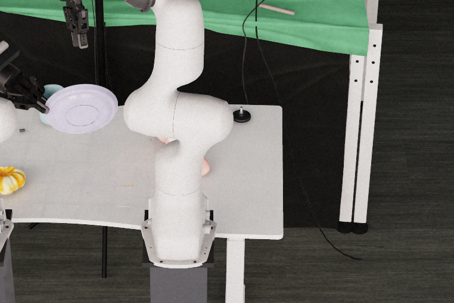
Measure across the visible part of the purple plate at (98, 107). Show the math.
True size ≈ 17.8 cm
Edges: (49, 109), (117, 109)
Size in the image = 117 - 49 = 68 px
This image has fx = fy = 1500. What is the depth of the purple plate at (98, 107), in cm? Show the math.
Depth = focal length × true size / size in the image = 1500 × 17.8 / 68 = 392.6 cm
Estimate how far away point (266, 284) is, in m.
4.735
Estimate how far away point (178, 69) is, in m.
3.364
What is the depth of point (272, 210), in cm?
392.2
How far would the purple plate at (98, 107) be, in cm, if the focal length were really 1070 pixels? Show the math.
Depth = focal length × true size / size in the image = 1070 × 17.8 / 68 = 280.1 cm
